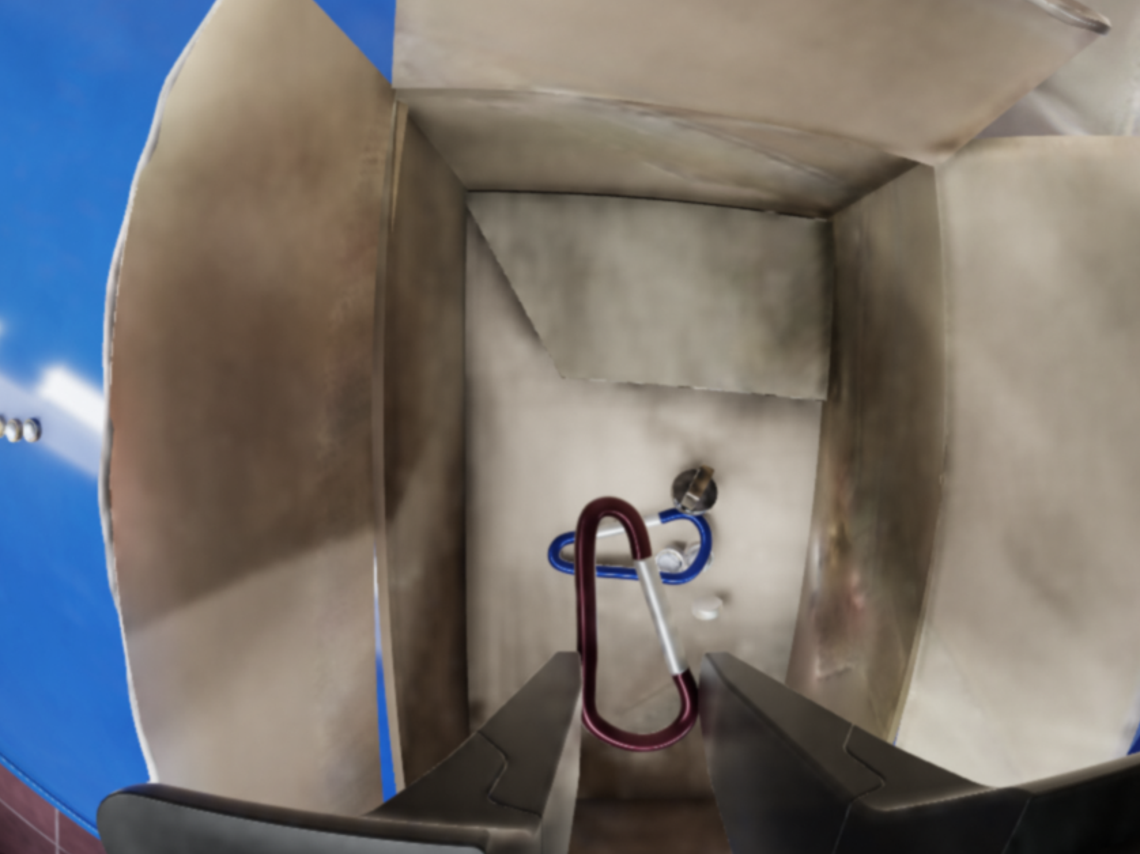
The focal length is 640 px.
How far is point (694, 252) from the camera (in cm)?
15.6
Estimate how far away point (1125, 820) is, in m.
0.034
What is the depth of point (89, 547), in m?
0.187
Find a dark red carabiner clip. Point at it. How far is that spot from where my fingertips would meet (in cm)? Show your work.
Where the fingertips would meet: at (630, 680), depth: about 10.7 cm
Dark red carabiner clip: at (642, 741), depth: about 10.7 cm
Ahead = object depth - fingertip depth = 10.7 - 10.7 = 0.0 cm
Right of the fingertips: about 0.2 cm
Down from the fingertips: about 1.1 cm
Total distance = sqrt(ahead^2 + right^2 + down^2) = sqrt(0.0^2 + 0.2^2 + 1.1^2) = 1.1 cm
